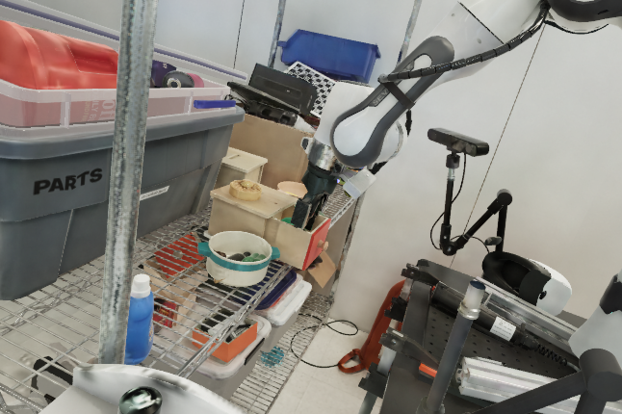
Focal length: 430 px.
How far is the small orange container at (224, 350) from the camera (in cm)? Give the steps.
True span ≈ 14.7 cm
Edge pixels: (220, 360), (257, 321)
Apparent span = √((257 − 220)² + (360 − 321)²) = 54 px
Depth = focal length × true span ÷ apparent span = 430 × 14.7 ÷ 54 = 117.1 cm
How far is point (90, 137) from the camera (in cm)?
59.7
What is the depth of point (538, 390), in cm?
41.6
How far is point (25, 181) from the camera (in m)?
0.555
